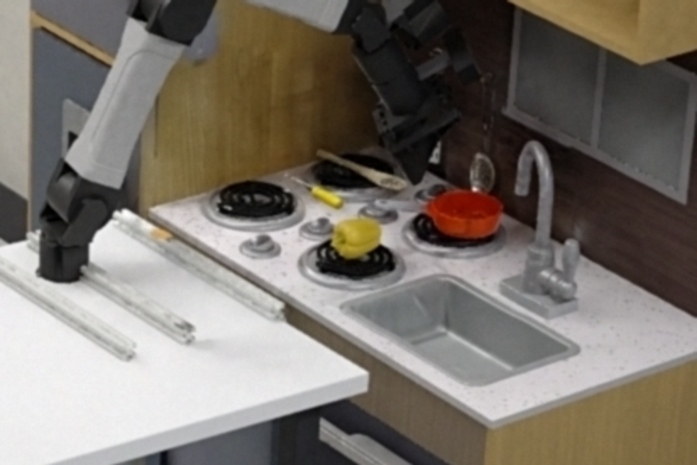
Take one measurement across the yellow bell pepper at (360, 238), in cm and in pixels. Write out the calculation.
True size ≈ 5.9 cm
Opposite edges: (332, 238), (379, 238)
Apparent size = 379 − 332 = 47 px
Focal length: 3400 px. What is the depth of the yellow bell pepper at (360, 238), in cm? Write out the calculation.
Depth = focal length × true size / apparent size = 3400 × 5.9 / 47 = 426.8 cm
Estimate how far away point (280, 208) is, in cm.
439.5
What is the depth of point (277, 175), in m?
4.532
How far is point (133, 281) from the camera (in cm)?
414.8
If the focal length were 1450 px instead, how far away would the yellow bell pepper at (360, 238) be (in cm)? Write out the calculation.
Depth = focal length × true size / apparent size = 1450 × 5.9 / 47 = 182.0 cm
